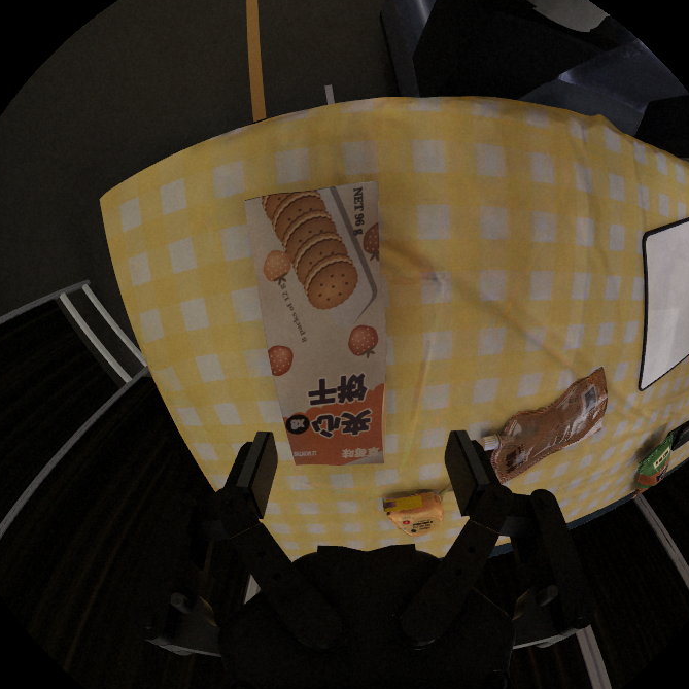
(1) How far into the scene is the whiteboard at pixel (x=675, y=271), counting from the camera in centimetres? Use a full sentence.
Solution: The distance from the camera to the whiteboard at pixel (x=675, y=271) is 19.8 centimetres.
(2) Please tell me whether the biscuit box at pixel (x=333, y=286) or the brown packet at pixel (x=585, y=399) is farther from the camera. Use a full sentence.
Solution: Measured from the camera, the farther of the biscuit box at pixel (x=333, y=286) and the brown packet at pixel (x=585, y=399) is the brown packet.
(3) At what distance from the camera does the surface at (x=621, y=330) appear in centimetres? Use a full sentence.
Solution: The range from the camera to the surface at (x=621, y=330) is 23.9 centimetres.
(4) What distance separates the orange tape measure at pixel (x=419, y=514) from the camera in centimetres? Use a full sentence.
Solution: The orange tape measure at pixel (x=419, y=514) appears at a camera distance of 30.3 centimetres.
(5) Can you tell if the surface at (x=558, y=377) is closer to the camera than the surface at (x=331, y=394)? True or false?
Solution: false
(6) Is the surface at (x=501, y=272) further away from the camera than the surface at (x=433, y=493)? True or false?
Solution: false
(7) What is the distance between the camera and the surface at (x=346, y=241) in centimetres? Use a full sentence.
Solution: In this image, the depth of the surface at (x=346, y=241) is roughly 17.3 centimetres.
